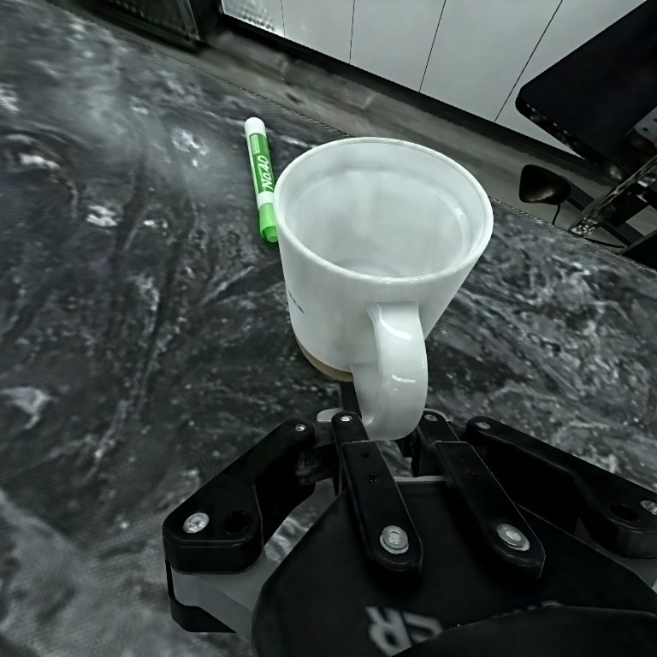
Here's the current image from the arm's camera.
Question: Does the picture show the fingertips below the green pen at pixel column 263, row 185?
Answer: yes

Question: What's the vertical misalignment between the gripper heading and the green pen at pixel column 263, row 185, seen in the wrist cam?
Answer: up by 5.2 in

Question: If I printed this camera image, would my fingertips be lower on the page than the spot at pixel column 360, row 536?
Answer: no

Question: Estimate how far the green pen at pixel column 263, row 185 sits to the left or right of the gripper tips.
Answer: left by 2.7 in

